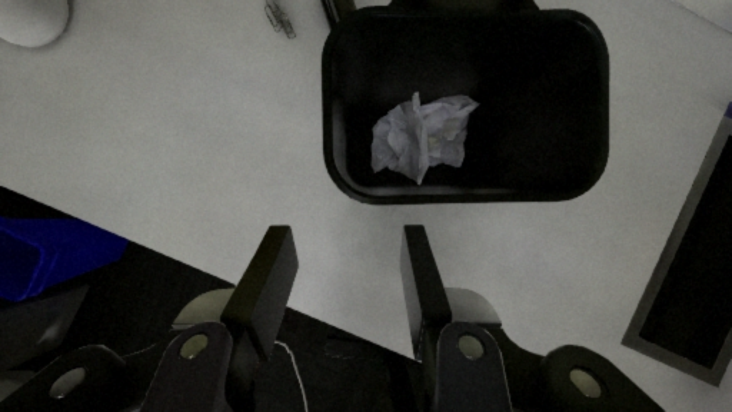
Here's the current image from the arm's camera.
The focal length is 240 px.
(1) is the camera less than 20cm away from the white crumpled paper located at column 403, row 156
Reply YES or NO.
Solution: NO
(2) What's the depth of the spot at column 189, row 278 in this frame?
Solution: approx. 115.2cm
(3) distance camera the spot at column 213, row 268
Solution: approx. 31.4cm
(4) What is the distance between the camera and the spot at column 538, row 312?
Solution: approx. 33.7cm
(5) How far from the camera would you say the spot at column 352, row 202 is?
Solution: approx. 32.1cm
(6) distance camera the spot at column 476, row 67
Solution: approx. 21.2cm
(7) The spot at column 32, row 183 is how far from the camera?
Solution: approx. 30.1cm
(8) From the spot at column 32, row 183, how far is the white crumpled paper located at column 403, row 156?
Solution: approx. 45.7cm
